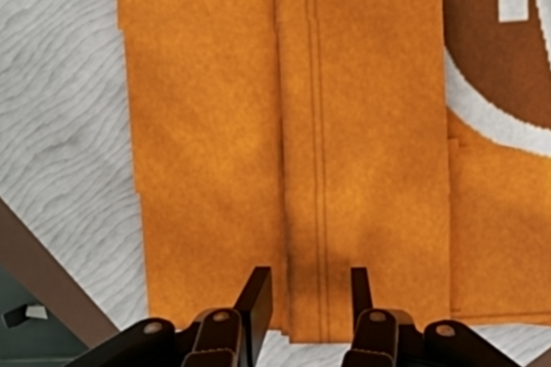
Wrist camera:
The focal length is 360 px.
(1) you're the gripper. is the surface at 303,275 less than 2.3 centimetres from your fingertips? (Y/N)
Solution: Y
